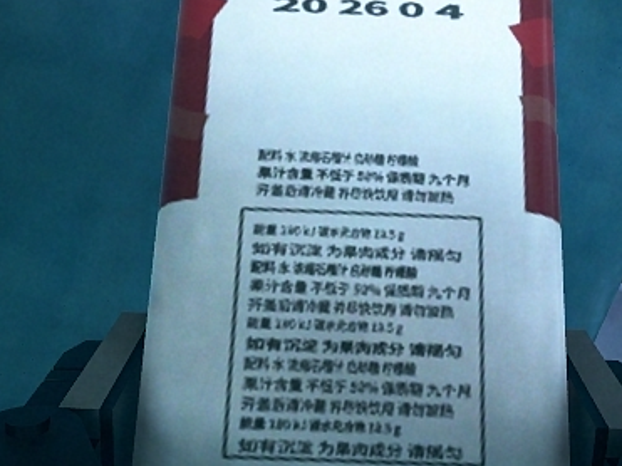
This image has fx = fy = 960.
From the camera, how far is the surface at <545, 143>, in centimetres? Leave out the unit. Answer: 13.6
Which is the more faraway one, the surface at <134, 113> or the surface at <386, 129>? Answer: surface at <134, 113>
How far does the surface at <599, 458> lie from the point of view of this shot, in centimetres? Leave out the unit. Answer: 11.7
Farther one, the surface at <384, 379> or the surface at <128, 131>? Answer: surface at <128, 131>
